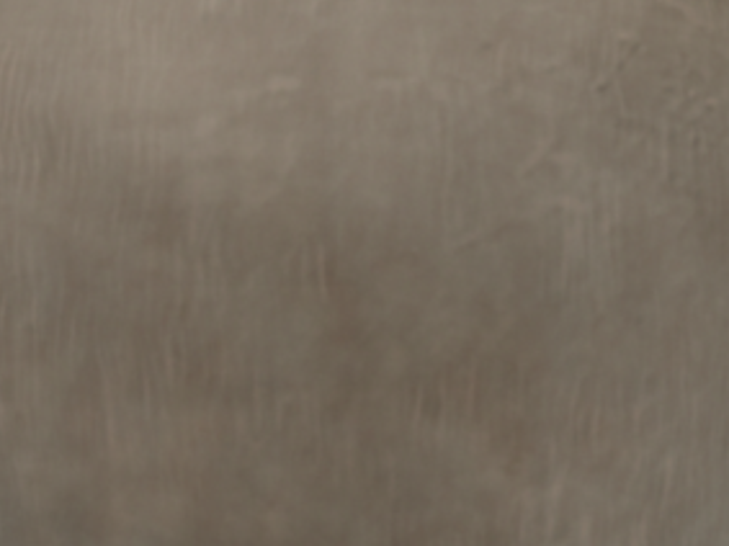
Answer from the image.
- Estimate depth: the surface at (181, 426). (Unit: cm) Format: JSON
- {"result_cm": 9.2}
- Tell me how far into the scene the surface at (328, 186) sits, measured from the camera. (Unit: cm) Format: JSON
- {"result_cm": 9.3}
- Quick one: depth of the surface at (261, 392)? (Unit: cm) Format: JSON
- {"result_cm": 9.3}
